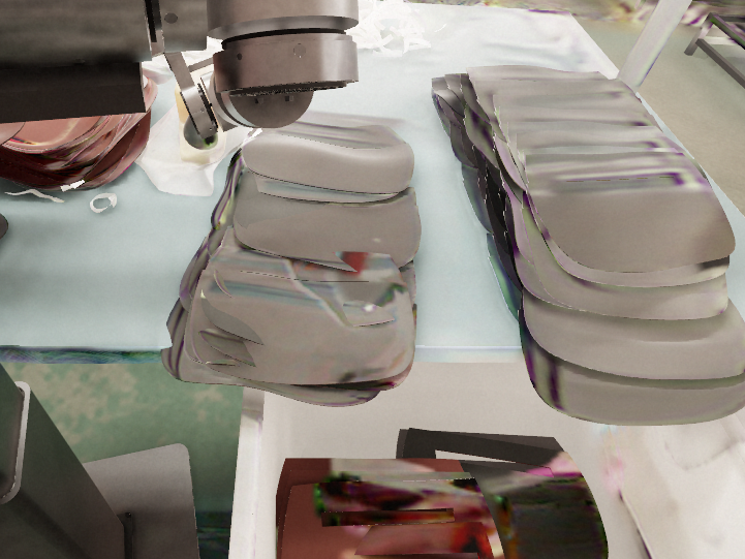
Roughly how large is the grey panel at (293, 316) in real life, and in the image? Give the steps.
Real span ≈ 31.6 cm
Edges: (191, 313), (413, 321)
Span in the image = √((413 − 191)² + (321 − 313)²) = 222 px
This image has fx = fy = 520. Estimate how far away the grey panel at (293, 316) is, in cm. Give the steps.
Depth = focal length × real span / span in the image = 520 × 31.6 / 222 = 74.0 cm
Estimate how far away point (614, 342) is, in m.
0.75
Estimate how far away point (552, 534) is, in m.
0.78
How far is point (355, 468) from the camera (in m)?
0.82
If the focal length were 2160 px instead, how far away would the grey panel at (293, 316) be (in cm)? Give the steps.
Depth = focal length × real span / span in the image = 2160 × 31.6 / 222 = 307.5 cm
